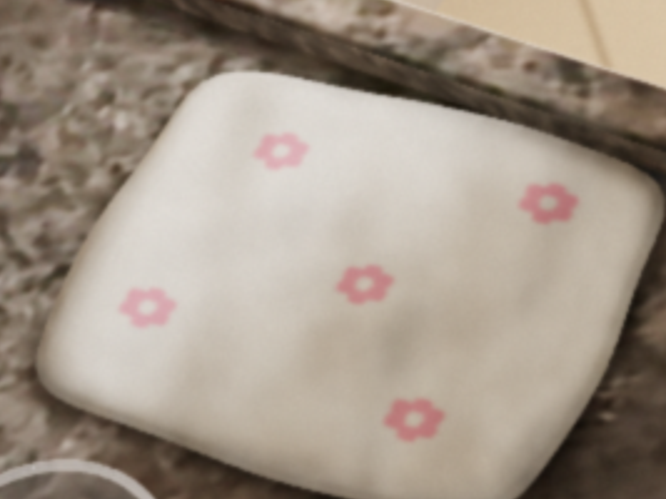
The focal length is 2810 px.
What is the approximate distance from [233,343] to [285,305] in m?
0.02

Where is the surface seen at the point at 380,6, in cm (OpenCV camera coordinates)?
(1.7, -8.7, 100.5)

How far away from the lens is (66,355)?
970 mm

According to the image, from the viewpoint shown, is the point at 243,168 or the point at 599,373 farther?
the point at 243,168

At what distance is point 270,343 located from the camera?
3.108 feet

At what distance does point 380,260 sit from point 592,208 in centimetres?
7.4

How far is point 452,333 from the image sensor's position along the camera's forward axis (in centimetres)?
92.8

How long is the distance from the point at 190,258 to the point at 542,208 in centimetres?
12.5

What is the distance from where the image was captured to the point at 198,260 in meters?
0.98

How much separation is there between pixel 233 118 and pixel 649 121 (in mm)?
158

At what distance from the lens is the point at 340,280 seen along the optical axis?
0.95 m

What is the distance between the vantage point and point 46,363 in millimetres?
972

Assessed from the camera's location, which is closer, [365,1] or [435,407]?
[435,407]

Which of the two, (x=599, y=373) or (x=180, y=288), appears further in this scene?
(x=180, y=288)

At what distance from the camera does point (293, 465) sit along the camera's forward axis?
0.92 metres

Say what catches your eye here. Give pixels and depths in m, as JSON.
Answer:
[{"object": "white dish towel", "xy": [407, 382], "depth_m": 0.923}]

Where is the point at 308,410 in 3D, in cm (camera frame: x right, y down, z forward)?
(-0.8, 5.3, 92.7)

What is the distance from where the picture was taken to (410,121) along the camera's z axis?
3.229ft
